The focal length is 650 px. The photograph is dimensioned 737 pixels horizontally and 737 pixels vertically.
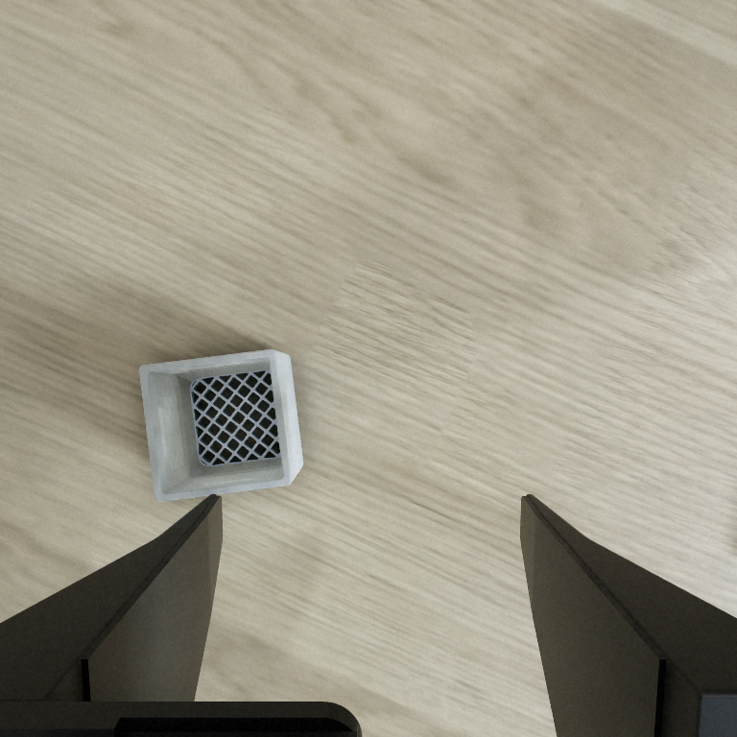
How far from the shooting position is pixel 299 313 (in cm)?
22.3

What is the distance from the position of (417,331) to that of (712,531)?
12.2 centimetres

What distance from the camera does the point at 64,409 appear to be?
8.73 inches

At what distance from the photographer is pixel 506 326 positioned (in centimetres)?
22.4

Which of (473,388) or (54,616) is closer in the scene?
(54,616)

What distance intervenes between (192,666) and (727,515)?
18.3 cm

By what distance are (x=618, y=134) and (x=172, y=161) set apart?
15.4cm

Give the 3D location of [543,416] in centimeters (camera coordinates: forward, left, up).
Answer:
(22.3, -6.0, -1.7)

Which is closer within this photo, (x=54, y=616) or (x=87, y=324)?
(x=54, y=616)

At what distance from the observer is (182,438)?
211 mm

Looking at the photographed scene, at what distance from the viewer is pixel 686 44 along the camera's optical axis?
0.741 ft

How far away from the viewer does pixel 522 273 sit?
0.224m

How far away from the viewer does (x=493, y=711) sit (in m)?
0.222

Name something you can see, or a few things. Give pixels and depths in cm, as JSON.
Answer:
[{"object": "white crate", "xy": [163, 379], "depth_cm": 19.8}]

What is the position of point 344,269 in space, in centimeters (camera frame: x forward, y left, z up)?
(22.3, 0.8, 3.4)

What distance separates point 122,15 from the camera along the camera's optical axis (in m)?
0.224

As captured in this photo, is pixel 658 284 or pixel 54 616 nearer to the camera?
pixel 54 616

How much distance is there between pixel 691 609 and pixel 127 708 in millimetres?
85
